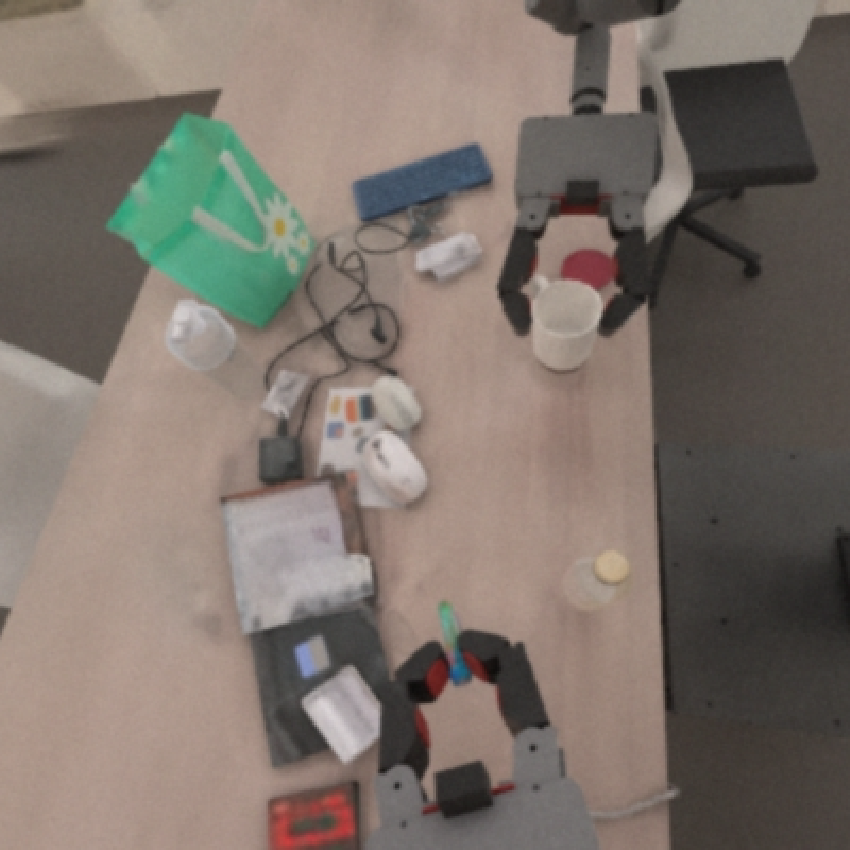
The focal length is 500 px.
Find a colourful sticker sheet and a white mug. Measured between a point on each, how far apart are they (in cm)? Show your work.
Colourful sticker sheet: pixel (341, 438), depth ≈ 82.1 cm
White mug: pixel (572, 315), depth ≈ 71.7 cm
Offset in the image plane ≈ 39.2 cm
Depth offset = 82.1 - 71.7 = 10.4 cm
Distance = √(offset in the image plane² + depth offset²) = √(39.2² + 10.4²) = 40.6 cm
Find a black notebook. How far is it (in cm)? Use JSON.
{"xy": [277, 653], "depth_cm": 69.8}
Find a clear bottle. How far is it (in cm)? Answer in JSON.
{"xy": [587, 583], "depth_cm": 50.6}
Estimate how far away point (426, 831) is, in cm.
39.0
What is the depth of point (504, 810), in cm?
38.5
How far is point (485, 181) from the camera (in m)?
0.98
